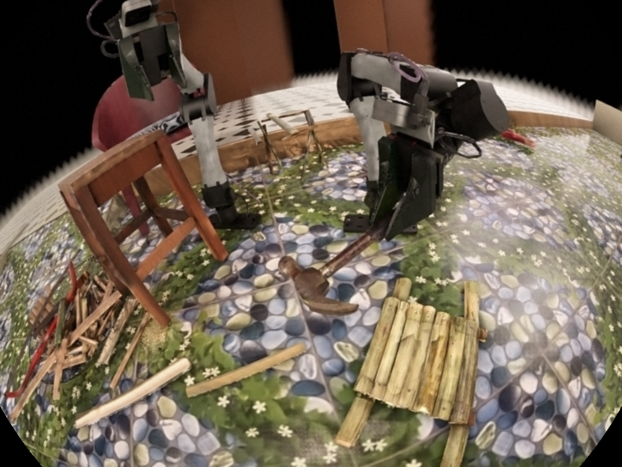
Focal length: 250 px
From the viewpoint of this photo, the pale yellow strip at (273, 359) is 38.9 cm away.
From the viewpoint of this photo, the long pale stick at (129, 394) is 32.7 cm away.
From the viewpoint of this photo, the brown wooden stool at (90, 196) is 29.1 cm away.
From the viewpoint of this photo, point (345, 133) is 115.1 cm away.
